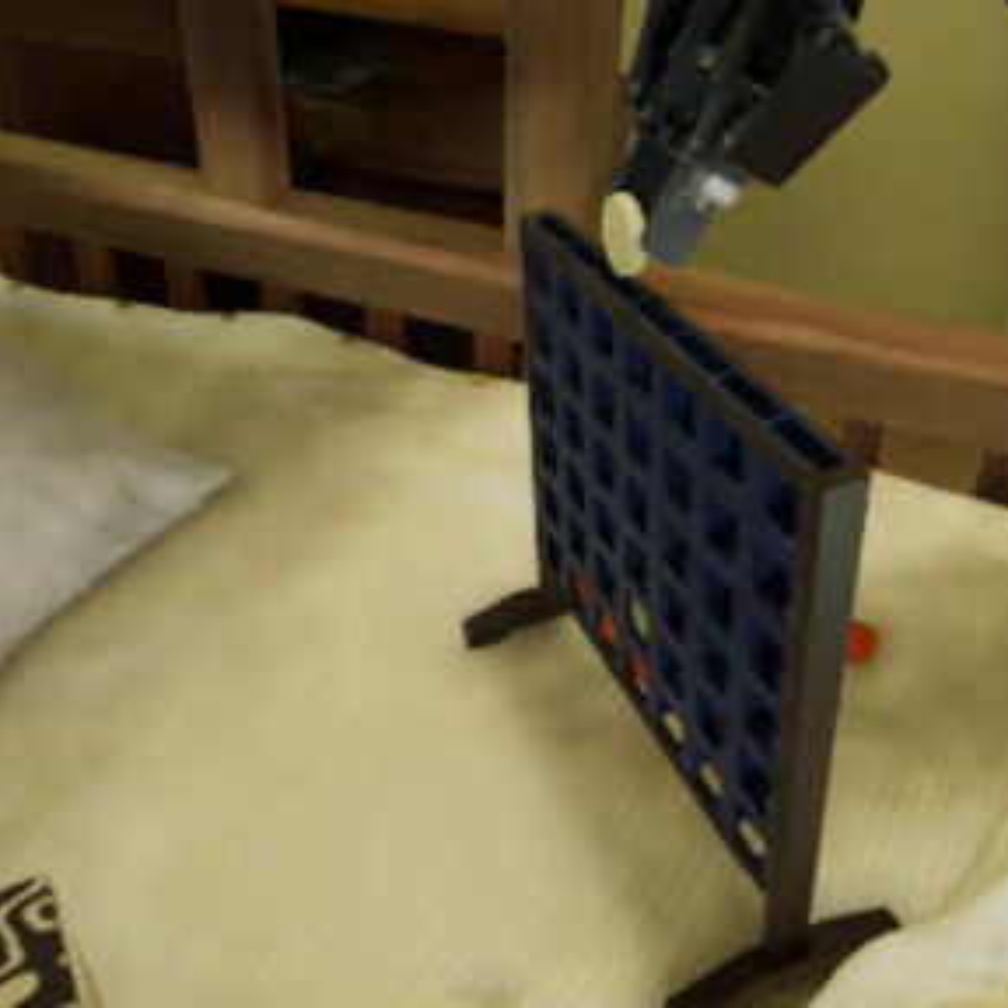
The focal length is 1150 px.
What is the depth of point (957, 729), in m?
0.589
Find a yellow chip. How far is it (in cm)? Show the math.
Location: (624, 204)
Edge pixels: (619, 193), (627, 275)
Span in the image = √((627 - 619)² + (275 - 193)²) = 82 px
True span ≈ 3.2 cm
Depth = focal length × true span / span in the image = 1150 × 3.2 / 82 = 44.9 cm
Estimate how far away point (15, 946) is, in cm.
35.0
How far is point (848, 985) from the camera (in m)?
0.429
